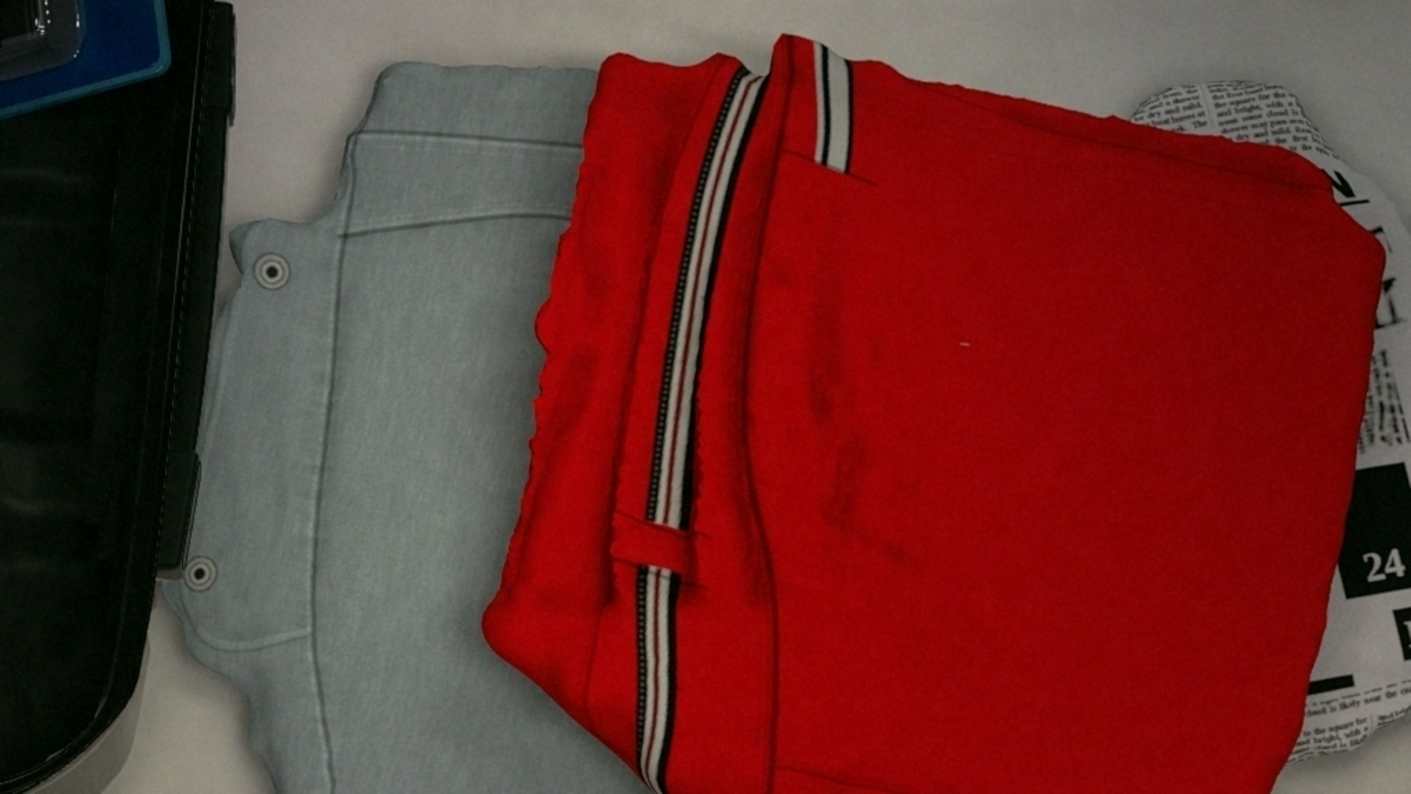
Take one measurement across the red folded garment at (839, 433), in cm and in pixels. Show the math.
Real size ≈ 29.7 cm
Edge pixels: (538, 380), (1344, 524)
Size in the image = √((1344 − 538)² + (524 − 380)²) = 819 px
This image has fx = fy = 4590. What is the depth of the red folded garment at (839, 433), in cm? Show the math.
Depth = focal length × real size / size in the image = 4590 × 29.7 / 819 = 166.5 cm
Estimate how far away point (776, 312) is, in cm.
164.9
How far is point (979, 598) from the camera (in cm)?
164.3
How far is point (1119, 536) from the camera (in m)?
1.659
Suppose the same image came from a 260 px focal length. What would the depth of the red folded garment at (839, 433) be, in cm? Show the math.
Depth = focal length × real size / size in the image = 260 × 29.7 / 819 = 9.4 cm
